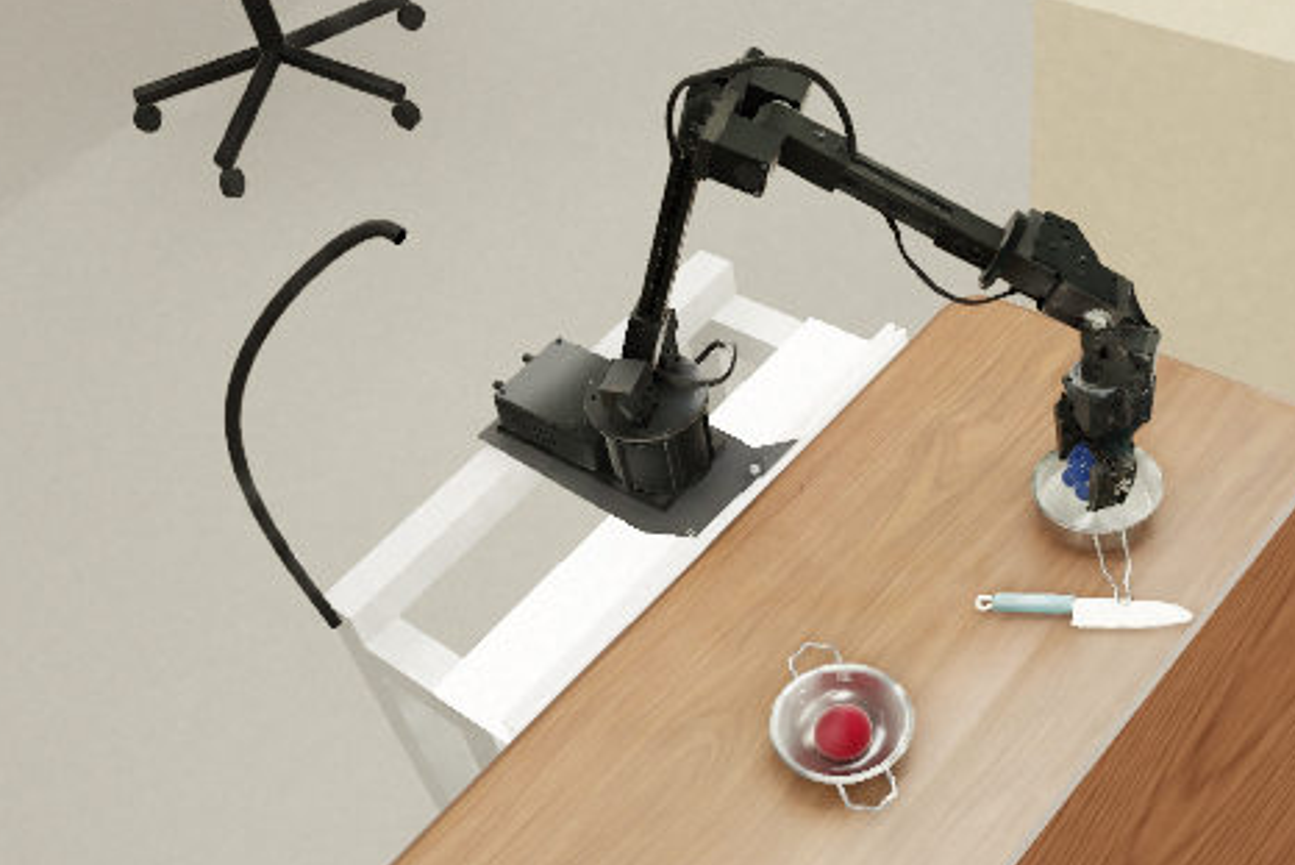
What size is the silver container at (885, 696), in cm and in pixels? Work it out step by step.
Actual size ≈ 9.8 cm
Edge pixels: (781, 695), (899, 757)
Size in the image = √((899 - 781)² + (757 - 695)²) = 133 px
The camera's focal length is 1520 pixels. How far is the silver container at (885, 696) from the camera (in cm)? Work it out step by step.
Depth = focal length × actual size / size in the image = 1520 × 9.8 / 133 = 112.0 cm
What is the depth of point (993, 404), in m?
1.25
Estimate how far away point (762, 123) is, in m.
0.98
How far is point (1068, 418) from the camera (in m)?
1.10
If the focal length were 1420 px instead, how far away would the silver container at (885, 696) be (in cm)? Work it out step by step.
Depth = focal length × actual size / size in the image = 1420 × 9.8 / 133 = 104.6 cm
